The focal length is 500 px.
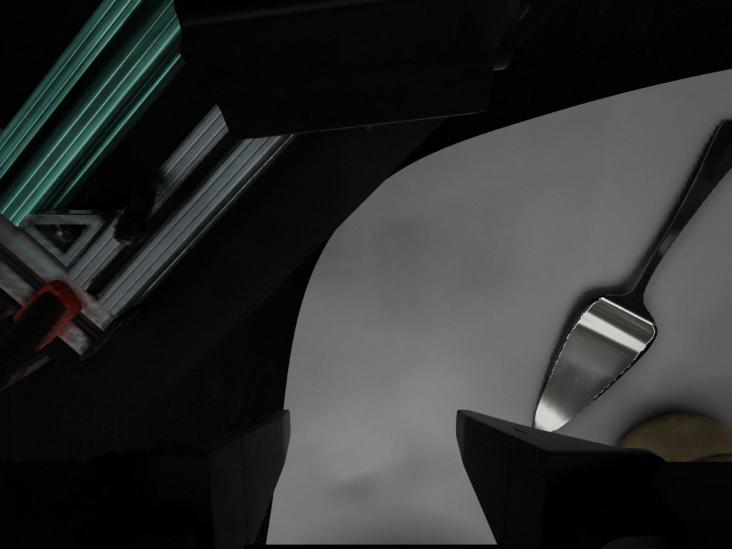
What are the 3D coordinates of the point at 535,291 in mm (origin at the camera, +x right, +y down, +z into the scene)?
(109, 11, 322)

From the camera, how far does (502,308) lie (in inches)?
12.82

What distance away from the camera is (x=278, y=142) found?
270 millimetres

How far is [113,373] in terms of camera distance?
0.345 meters

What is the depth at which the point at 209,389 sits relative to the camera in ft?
3.942

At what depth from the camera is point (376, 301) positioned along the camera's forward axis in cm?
32.8

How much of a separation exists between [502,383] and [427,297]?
0.079 m

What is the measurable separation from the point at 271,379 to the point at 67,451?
1.850 ft

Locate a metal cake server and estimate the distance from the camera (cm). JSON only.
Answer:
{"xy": [626, 329], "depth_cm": 30.9}

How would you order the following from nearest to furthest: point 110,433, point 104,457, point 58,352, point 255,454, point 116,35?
point 104,457 < point 255,454 < point 116,35 < point 58,352 < point 110,433

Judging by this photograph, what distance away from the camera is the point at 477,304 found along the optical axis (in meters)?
0.326

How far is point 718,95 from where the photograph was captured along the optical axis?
291 millimetres

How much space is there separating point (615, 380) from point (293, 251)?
22.2cm

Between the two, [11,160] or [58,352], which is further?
[58,352]

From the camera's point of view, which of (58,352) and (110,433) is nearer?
(58,352)

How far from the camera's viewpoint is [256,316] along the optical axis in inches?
45.44

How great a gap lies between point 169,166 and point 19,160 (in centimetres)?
8.8

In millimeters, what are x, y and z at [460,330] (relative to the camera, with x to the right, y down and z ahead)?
(63, 37, 330)
